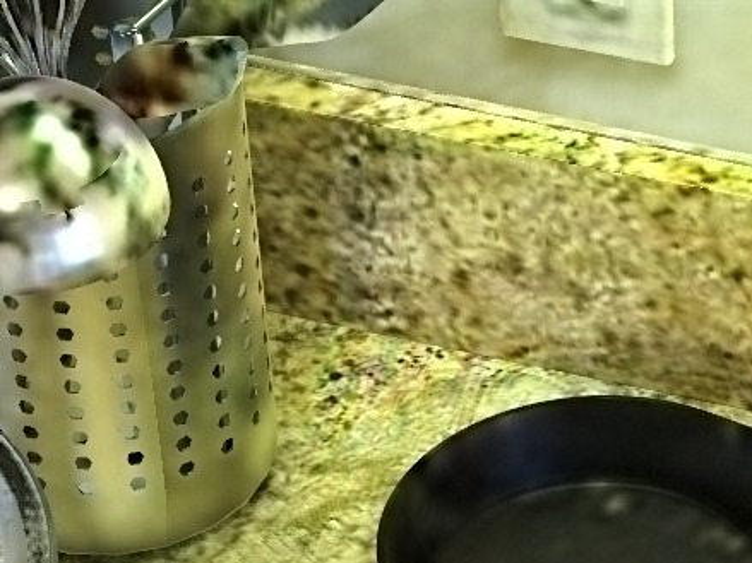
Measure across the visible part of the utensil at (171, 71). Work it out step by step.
True size ≈ 2.6 cm
Opposite edges: (167, 39), (177, 112)
Size in pixels = √((177 - 167)² + (112 - 39)²) = 74 px
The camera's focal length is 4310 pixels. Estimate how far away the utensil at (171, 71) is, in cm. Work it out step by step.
Distance from the camera = focal length × true size / size in pixels = 4310 × 2.6 / 74 = 151.4 cm
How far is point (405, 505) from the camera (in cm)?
154.6
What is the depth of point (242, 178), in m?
1.51
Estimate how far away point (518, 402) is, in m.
1.63
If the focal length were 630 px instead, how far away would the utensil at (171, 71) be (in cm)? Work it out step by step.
Distance from the camera = focal length × true size / size in pixels = 630 × 2.6 / 74 = 22.1 cm
